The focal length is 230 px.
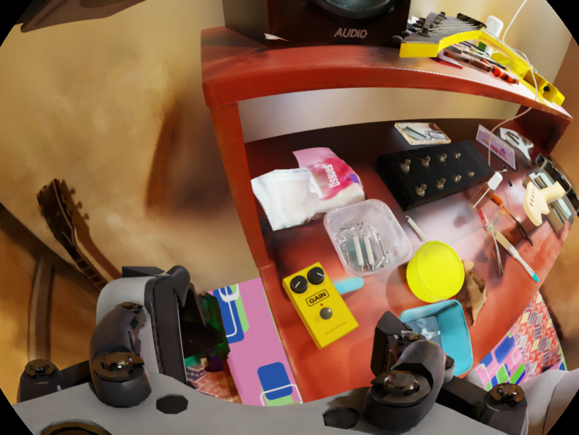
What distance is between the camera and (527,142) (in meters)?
0.614

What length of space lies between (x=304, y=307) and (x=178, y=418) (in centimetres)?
27.8

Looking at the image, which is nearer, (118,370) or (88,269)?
(118,370)

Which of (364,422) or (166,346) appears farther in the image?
(166,346)

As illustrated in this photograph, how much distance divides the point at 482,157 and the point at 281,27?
0.630 metres

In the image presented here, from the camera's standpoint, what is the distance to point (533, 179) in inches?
17.47

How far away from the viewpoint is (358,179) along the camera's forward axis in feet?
1.292

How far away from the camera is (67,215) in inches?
14.45

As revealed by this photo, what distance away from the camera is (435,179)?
0.420m

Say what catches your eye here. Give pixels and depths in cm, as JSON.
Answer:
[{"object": "dark guitar", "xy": [47, 202], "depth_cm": 32.9}, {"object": "small yellow pedal", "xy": [306, 284], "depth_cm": 28.8}, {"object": "long black box", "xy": [442, 171], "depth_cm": 43.1}, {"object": "clear tub", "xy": [371, 212], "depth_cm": 37.5}, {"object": "yellow guitar", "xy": [433, 33], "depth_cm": 14.6}]

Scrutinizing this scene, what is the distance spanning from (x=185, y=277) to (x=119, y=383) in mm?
70

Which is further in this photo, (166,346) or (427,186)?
(427,186)

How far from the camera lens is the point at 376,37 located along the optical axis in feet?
0.601

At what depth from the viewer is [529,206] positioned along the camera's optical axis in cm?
23.1

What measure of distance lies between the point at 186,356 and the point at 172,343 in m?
1.086

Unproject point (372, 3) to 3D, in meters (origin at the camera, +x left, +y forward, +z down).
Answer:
(-0.079, 0.145, -0.205)

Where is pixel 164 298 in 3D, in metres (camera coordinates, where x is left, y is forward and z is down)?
(0.046, 0.073, 0.030)

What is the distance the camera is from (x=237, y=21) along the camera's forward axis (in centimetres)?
21.2
